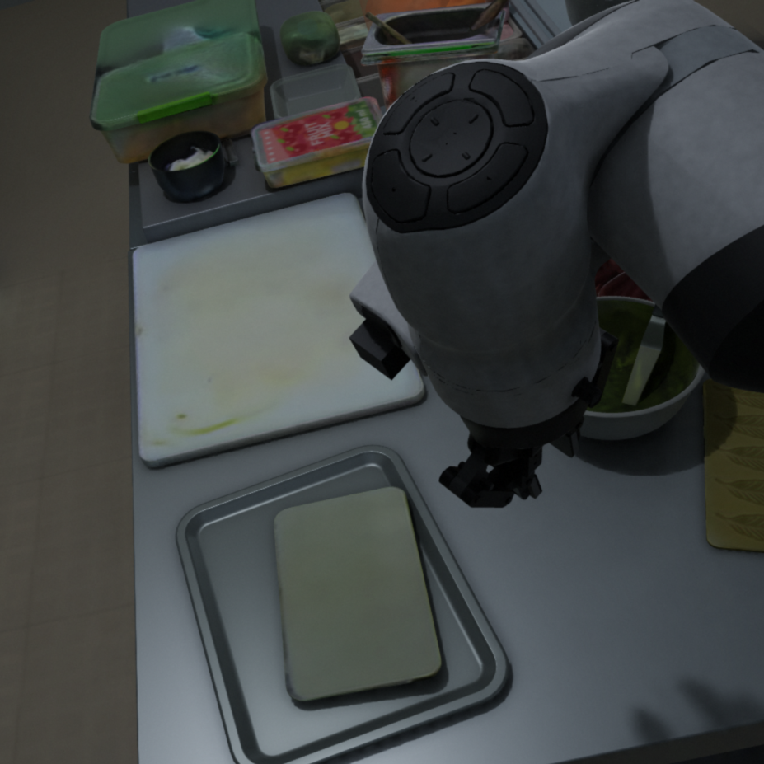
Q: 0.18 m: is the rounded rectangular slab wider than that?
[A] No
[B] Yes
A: [A]
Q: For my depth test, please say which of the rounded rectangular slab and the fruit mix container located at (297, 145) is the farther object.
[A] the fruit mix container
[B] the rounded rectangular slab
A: [A]
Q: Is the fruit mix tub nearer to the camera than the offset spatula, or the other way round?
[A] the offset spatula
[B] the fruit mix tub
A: [A]
